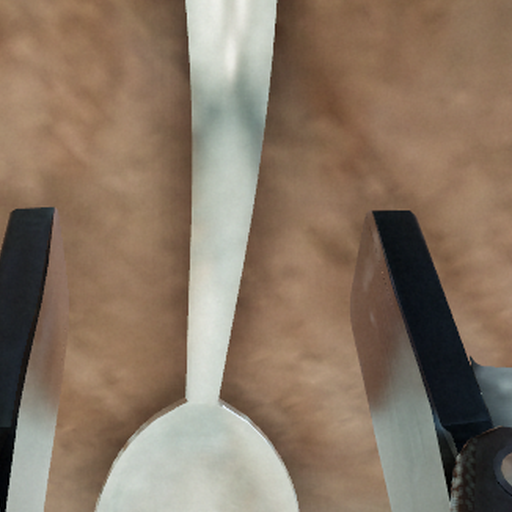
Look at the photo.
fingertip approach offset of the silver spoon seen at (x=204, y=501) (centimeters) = 1.0
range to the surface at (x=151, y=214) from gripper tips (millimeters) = 17
